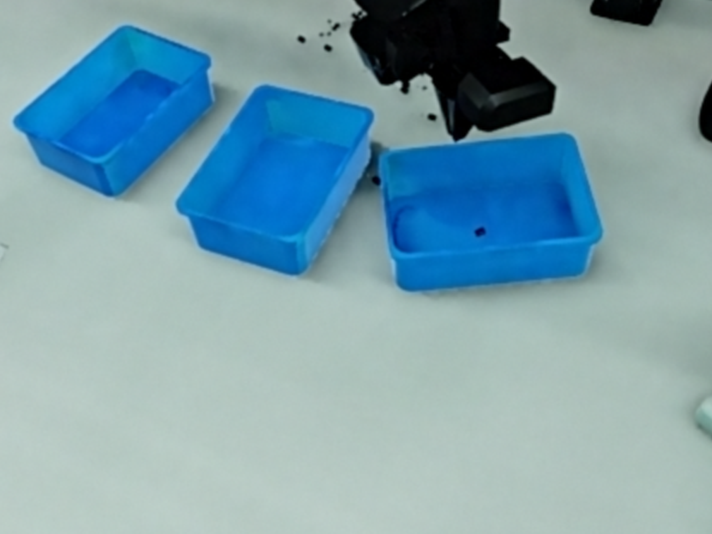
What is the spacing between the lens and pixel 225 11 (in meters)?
1.042

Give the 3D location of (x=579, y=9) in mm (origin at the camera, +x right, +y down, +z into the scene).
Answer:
(237, -274, 995)

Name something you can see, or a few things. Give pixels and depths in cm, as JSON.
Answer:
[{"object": "blue plastic bin", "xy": [251, 218], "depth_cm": 84.0}]

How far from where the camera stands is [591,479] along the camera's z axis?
0.664m

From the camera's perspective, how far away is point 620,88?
914 millimetres

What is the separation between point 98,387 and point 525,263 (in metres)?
0.362

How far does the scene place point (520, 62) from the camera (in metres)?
0.668

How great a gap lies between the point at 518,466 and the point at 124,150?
1.485 ft

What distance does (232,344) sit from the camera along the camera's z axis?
0.759 meters

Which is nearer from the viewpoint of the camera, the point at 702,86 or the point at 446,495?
the point at 446,495

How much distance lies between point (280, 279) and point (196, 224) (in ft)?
0.285

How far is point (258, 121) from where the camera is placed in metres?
0.884

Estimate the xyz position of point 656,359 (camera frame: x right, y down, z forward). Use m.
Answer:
(0.232, 0.072, 0.722)

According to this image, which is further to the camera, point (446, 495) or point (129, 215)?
point (129, 215)

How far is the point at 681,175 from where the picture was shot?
2.748ft

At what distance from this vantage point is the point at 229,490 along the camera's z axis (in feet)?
2.225

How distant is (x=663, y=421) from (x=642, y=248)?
0.544 feet

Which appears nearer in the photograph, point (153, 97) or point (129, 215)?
point (129, 215)
